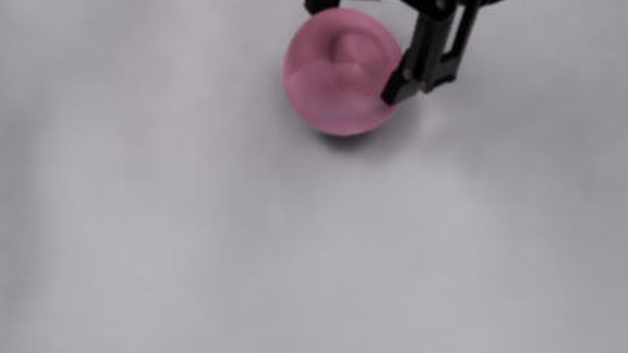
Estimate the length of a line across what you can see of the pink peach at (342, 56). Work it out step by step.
Actual size ~ 6.5 cm
Opposite edges: (340, 135), (344, 7)
Size in pixels = sqrt((344 - 340)**2 + (135 - 7)**2) = 128 px
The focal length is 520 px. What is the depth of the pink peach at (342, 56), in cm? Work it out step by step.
Distance = focal length * actual size / size in pixels = 520 * 6.5 / 128 = 26.4 cm
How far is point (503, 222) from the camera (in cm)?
28.4
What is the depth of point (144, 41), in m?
0.310
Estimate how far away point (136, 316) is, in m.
0.261
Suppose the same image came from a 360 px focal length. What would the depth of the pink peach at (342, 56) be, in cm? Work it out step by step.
Distance = focal length * actual size / size in pixels = 360 * 6.5 / 128 = 18.3 cm
